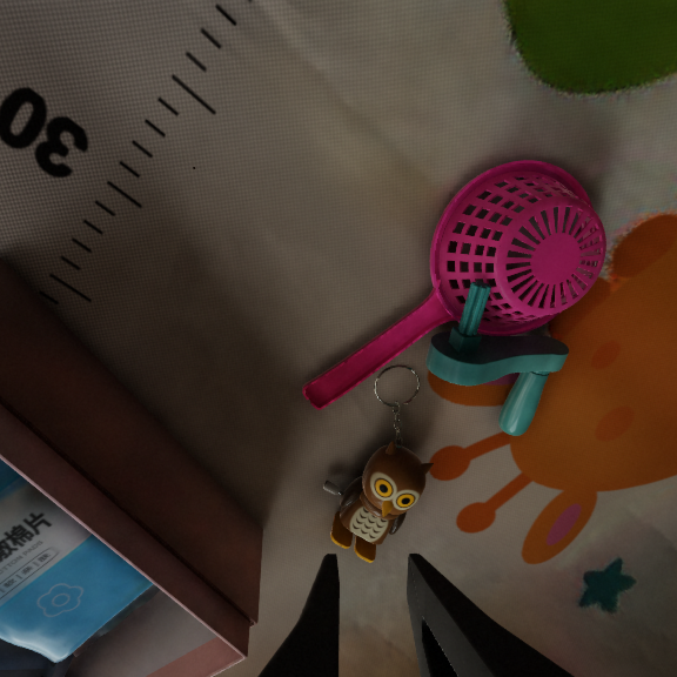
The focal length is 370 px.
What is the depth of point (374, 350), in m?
0.192
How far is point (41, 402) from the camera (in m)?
0.140
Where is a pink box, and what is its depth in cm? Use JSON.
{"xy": [32, 379], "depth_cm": 14.2}
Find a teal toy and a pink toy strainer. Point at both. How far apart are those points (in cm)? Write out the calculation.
Teal toy: pixel (455, 357), depth ≈ 16.4 cm
Pink toy strainer: pixel (562, 255), depth ≈ 15.2 cm
Gap in the image plane ≈ 5.7 cm
Depth gap = 16.4 - 15.2 = 1.2 cm
Total distance = √(gap in the image plane² + depth gap²) = √(5.7² + 1.2²) = 5.8 cm
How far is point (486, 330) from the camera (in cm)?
19.2
